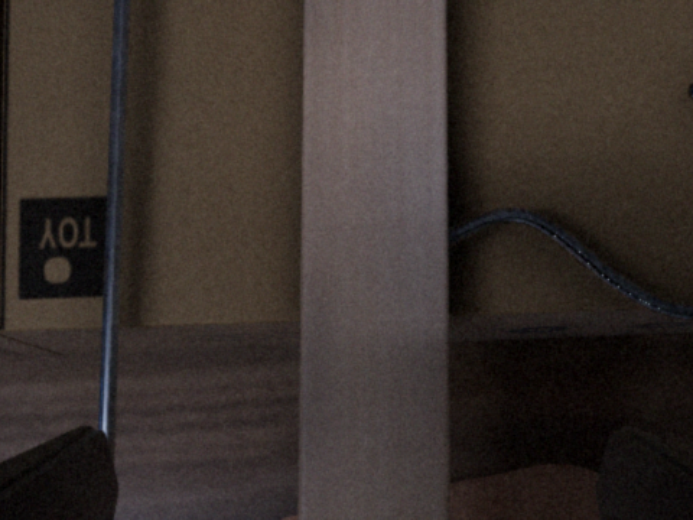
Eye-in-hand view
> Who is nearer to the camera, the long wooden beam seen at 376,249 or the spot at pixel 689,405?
The long wooden beam seen at 376,249.
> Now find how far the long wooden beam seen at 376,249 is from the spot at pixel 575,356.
95 millimeters.
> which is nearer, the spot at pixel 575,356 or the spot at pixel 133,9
The spot at pixel 133,9.
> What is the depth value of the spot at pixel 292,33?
213 millimeters.
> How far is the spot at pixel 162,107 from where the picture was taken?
210 millimeters.
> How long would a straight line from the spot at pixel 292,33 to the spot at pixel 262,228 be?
41 millimeters.
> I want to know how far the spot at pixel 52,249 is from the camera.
205 millimeters.
